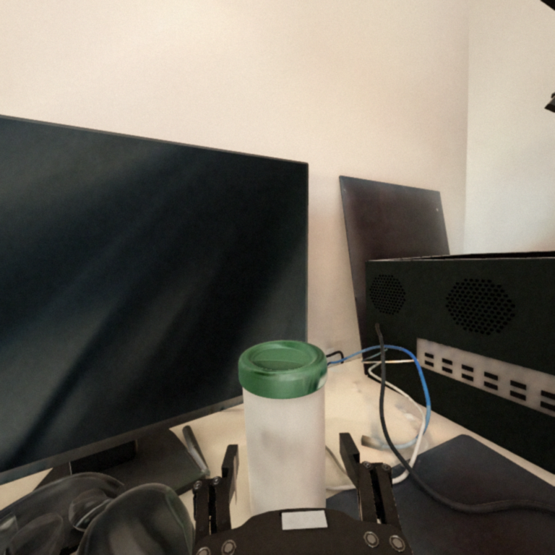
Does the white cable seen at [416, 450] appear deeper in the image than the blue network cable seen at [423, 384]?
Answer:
No
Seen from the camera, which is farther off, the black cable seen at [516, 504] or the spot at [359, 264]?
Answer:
The spot at [359, 264]
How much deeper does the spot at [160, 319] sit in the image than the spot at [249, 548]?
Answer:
Roughly 0.154 m
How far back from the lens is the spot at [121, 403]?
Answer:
Roughly 0.245 m
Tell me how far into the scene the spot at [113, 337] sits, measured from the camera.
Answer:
Roughly 0.236 m
